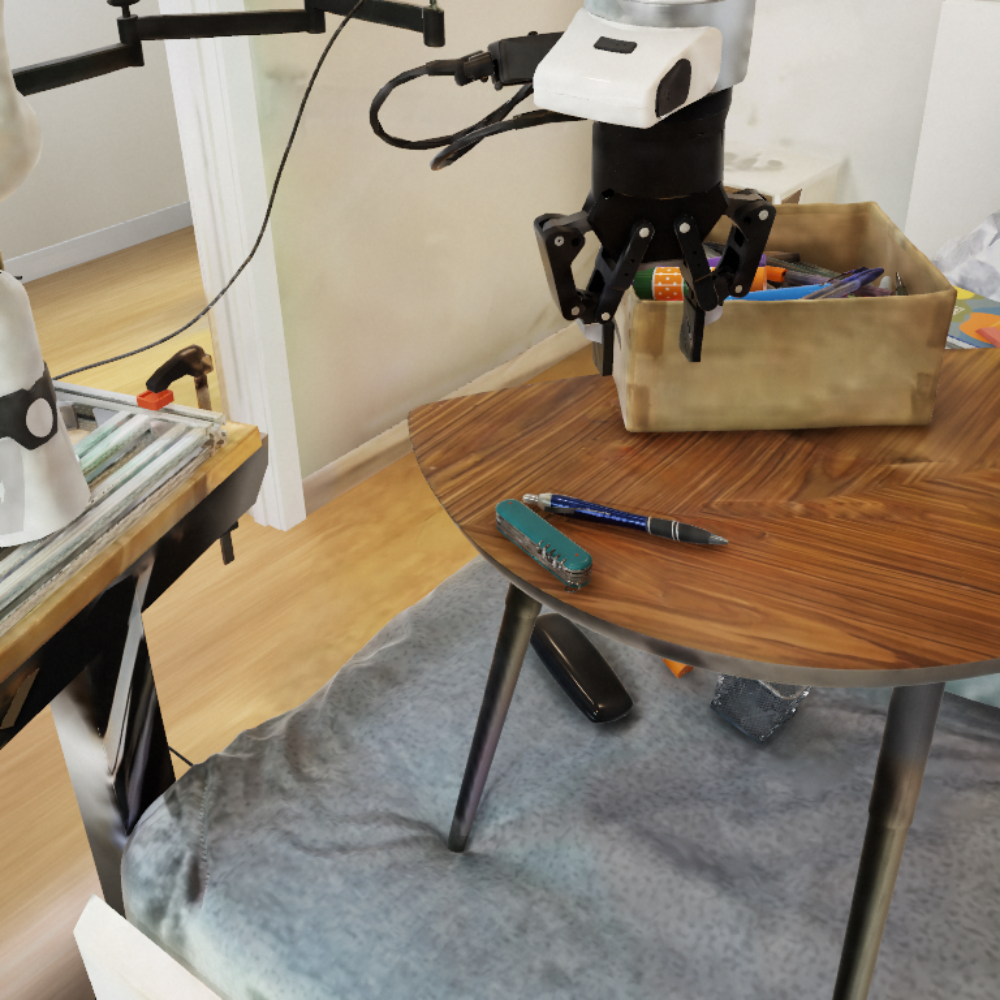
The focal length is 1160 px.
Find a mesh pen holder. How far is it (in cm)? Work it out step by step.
Position in the image: (742, 710)
Edge pixels: (709, 704), (791, 716)
Size in the image = sqrt((791 - 709)**2 + (716 - 704)**2) = 83 px
Real size ~ 9.2 cm
Distance from the camera = focal length * real size / size in the image = 1160 * 9.2 / 83 = 128.6 cm
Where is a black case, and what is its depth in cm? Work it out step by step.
Position in the image: (551, 638)
Edge pixels: (557, 684), (599, 652)
Size in the image = sqrt((599 - 557)**2 + (684 - 652)**2) = 53 px
Real size ~ 6.3 cm
Distance from the camera = focal length * real size / size in the image = 1160 * 6.3 / 53 = 137.9 cm
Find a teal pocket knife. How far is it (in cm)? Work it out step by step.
Position in the image: (557, 548)
Edge pixels: (531, 556), (556, 528)
Size in the image = sqrt((556 - 531)**2 + (556 - 528)**2) = 38 px
Real size ~ 2.4 cm
Distance from the camera = focal length * real size / size in the image = 1160 * 2.4 / 38 = 73.3 cm
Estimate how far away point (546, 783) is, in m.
1.215
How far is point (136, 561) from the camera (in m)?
1.197
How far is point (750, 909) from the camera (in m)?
1.082
